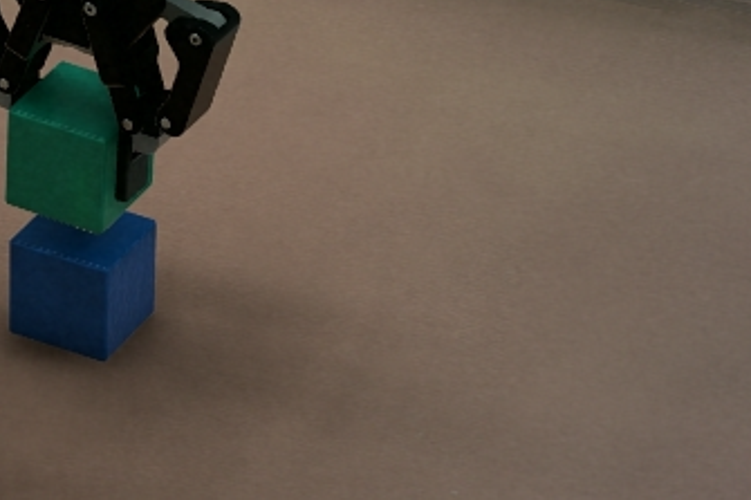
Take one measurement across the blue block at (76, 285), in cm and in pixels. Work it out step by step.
Real span ≈ 6.7 cm
Opposite edges: (9, 285), (154, 285)
Span in pixels = 154 - 9 = 145 px
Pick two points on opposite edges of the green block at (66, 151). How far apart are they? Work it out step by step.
Real span ≈ 7.0 cm
Opposite edges: (16, 101), (125, 210)
Span in pixels = √((125 - 16)² + (210 - 101)²) = 154 px
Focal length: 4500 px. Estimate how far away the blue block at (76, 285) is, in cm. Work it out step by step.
Distance from the camera = focal length · real span / span in pixels = 4500 · 6.7 / 145 = 207.9 cm
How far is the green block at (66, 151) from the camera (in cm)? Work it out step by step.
Distance from the camera = focal length · real span / span in pixels = 4500 · 7.0 / 154 = 204.5 cm
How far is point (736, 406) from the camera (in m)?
1.993
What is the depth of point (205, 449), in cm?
196.3
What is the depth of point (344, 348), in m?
2.031
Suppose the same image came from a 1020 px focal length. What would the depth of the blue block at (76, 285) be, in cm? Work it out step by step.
Distance from the camera = focal length · real span / span in pixels = 1020 · 6.7 / 145 = 47.1 cm
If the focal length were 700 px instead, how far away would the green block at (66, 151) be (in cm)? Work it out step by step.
Distance from the camera = focal length · real span / span in pixels = 700 · 7.0 / 154 = 31.8 cm
